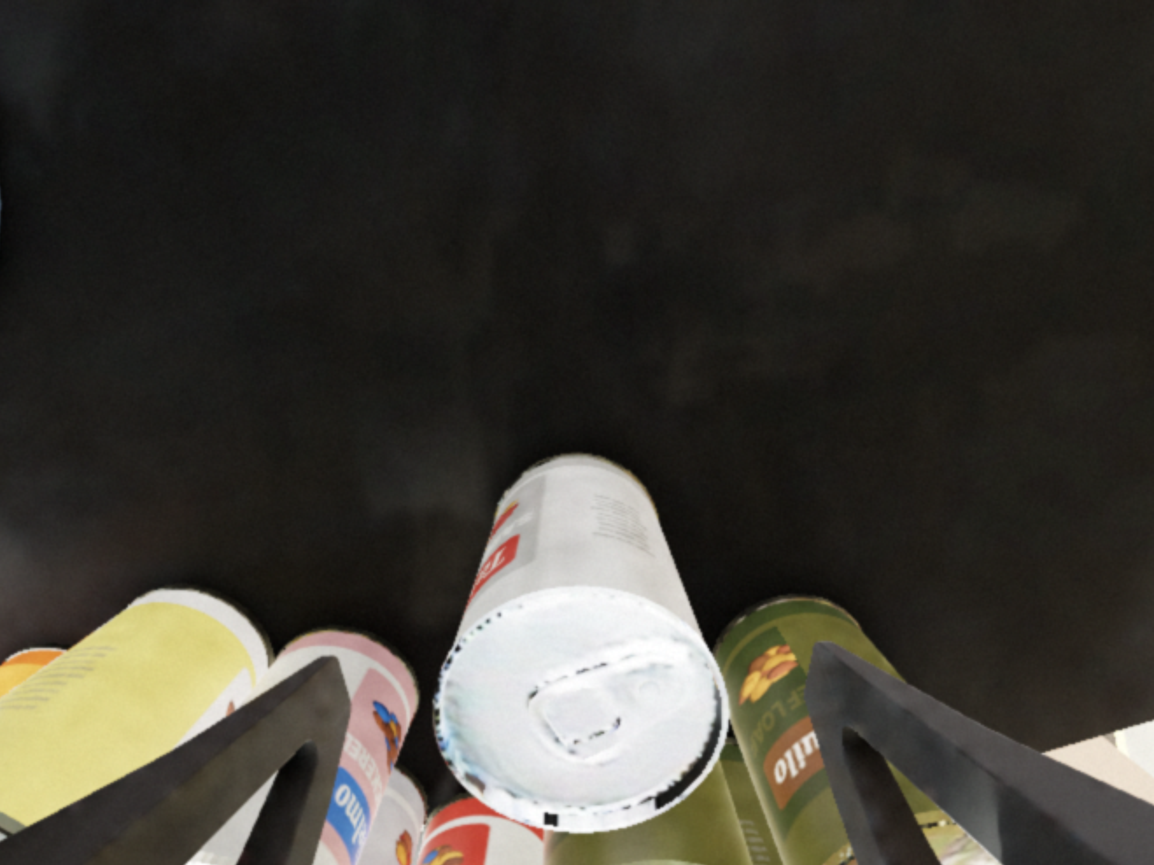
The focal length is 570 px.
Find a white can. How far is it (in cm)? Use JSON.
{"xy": [640, 717], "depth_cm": 10.3}
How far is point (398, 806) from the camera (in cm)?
20.6
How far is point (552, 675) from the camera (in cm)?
10.2
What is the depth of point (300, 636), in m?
0.197
